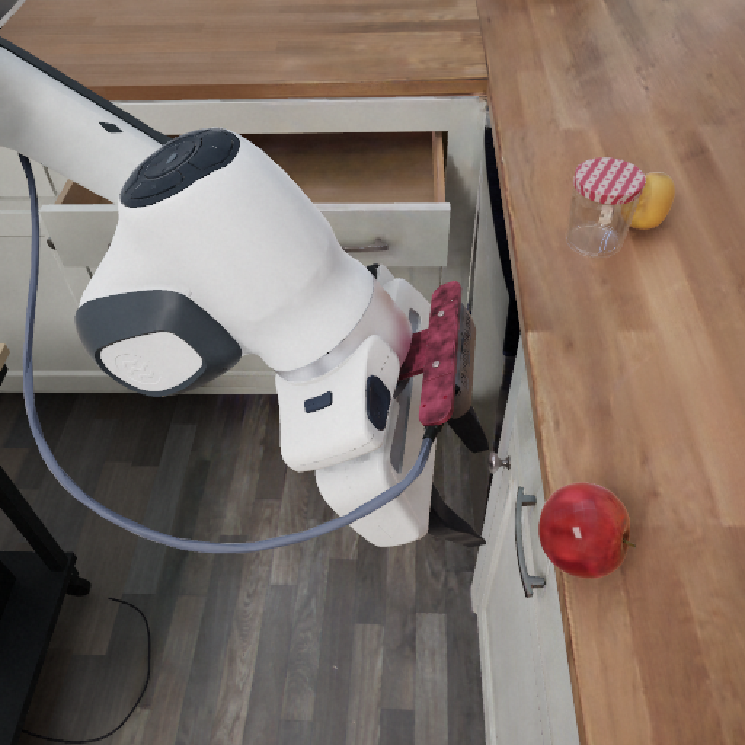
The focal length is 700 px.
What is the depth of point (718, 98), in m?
1.158
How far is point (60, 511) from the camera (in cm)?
173.4
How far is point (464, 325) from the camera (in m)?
0.461
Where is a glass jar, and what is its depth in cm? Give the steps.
Position in the image: (607, 237)
Endpoints: (567, 219), (628, 230)
Apparent span = √((628 − 567)² + (230 − 219)²) = 62 px
Physical span ≈ 7.5 cm
Depth = focal length × physical span ÷ apparent span = 700 × 7.5 ÷ 62 = 84.7 cm
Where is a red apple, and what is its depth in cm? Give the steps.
Position in the image: (582, 543)
Endpoints: (574, 483), (595, 579)
Apparent span = √((595 − 574)² + (579 − 483)²) = 98 px
Physical span ≈ 7.9 cm
Depth = focal length × physical span ÷ apparent span = 700 × 7.9 ÷ 98 = 56.4 cm
